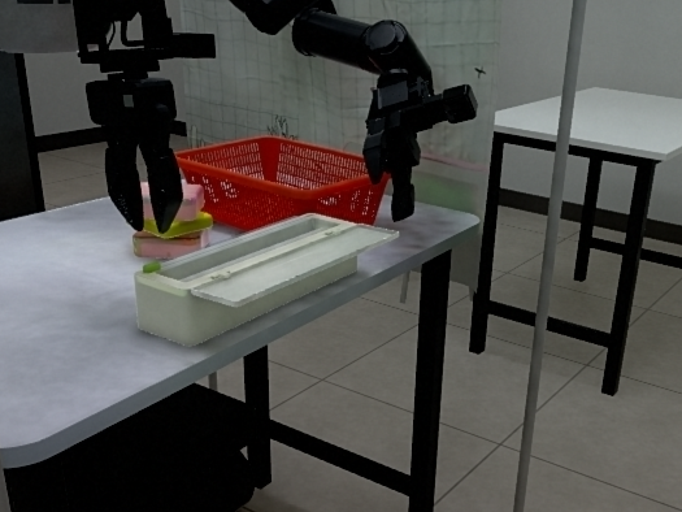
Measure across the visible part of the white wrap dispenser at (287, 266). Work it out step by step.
Real size ≈ 36.4 cm
Edge pixels: (136, 315), (398, 232)
Size in pixels = √((398 − 136)² + (315 − 232)²) = 275 px
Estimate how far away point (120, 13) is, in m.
0.911
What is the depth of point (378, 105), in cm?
135.7
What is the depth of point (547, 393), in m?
2.530
